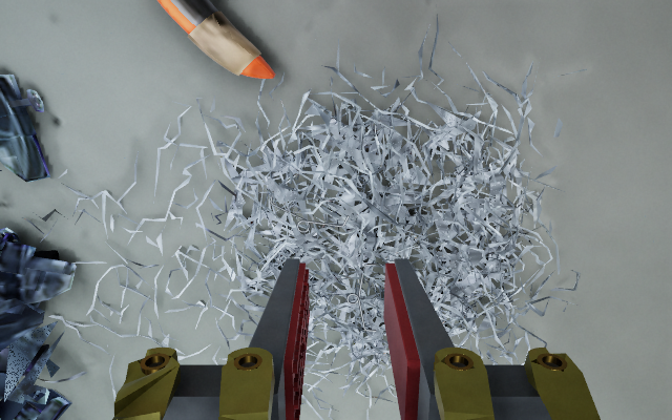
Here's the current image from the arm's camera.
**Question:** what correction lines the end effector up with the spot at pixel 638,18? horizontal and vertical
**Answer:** You'd go 10.8 centimeters right and 8.9 centimeters up.

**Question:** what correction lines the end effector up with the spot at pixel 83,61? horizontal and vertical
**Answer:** You'd go 10.0 centimeters left and 7.3 centimeters up.

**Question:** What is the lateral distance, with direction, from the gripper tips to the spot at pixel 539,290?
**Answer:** Best guess: 8.4 centimeters right.

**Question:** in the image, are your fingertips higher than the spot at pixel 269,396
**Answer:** Yes.

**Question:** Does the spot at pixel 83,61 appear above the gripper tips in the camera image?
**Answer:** Yes.

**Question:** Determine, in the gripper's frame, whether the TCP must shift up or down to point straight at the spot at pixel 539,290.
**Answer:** You'd move down.

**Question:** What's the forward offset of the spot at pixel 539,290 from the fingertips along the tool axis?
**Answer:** Around 4.4 centimeters forward.

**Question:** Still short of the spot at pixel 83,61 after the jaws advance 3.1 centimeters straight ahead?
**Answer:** Yes.

